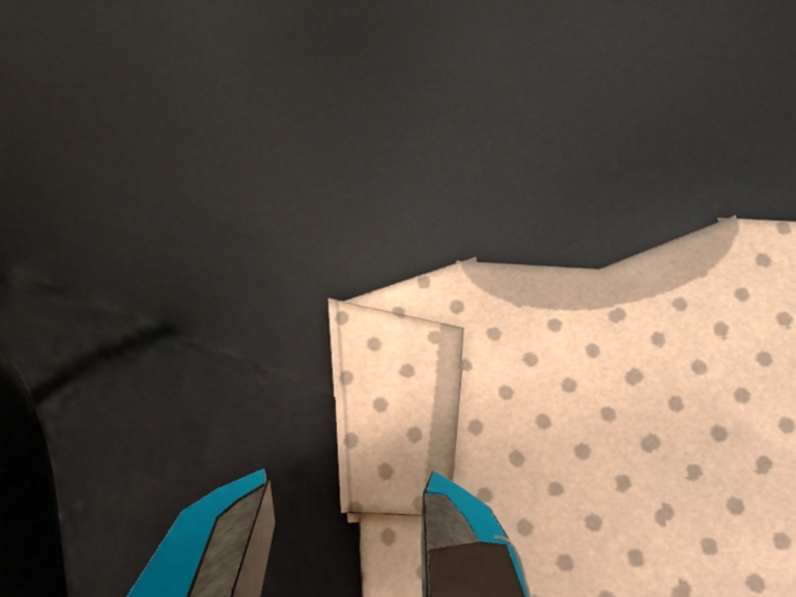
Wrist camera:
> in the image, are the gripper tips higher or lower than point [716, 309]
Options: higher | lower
lower
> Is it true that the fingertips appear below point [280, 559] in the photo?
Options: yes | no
no
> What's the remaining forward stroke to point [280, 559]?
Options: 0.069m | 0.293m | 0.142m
0.069m
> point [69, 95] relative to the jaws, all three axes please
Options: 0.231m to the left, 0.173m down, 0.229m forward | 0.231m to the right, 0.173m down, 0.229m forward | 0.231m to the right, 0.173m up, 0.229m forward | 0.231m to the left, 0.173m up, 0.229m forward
0.231m to the left, 0.173m up, 0.229m forward
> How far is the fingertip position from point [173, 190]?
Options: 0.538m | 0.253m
0.253m
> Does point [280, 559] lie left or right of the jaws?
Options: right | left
left
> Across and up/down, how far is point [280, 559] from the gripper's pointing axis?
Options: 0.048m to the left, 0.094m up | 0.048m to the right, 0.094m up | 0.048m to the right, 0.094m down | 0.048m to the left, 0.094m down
0.048m to the left, 0.094m down
